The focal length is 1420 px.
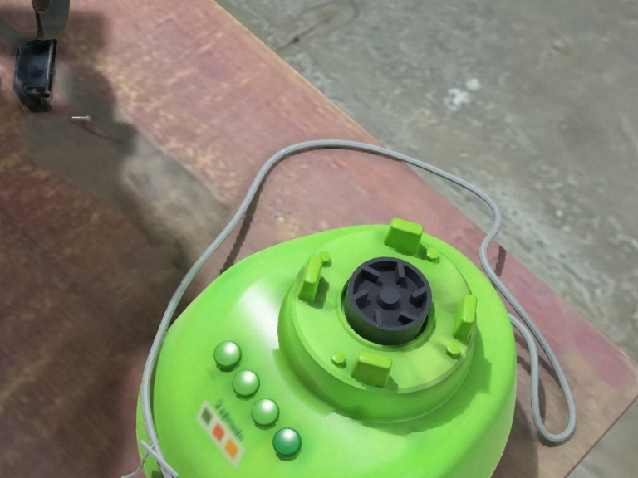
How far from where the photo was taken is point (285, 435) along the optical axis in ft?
2.35

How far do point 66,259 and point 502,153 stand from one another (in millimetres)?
1052

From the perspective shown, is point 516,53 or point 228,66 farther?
point 516,53

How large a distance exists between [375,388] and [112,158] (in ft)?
0.94

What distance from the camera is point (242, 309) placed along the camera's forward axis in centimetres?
74.9

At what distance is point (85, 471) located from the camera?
0.79 metres

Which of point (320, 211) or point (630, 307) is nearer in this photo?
point (320, 211)

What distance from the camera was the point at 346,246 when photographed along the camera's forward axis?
0.74 metres

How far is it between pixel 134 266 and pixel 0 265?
8.0cm

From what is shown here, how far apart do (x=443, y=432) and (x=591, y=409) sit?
0.16 meters

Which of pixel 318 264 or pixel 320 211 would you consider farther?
pixel 320 211

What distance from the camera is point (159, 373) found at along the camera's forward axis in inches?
30.32

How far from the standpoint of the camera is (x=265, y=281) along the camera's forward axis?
756 millimetres

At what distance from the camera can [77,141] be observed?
35.61 inches

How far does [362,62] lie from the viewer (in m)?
1.88

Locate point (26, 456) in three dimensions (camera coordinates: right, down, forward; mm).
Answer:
(-162, 121, 788)

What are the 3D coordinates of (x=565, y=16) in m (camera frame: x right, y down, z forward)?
(0.343, -0.311, 1.970)
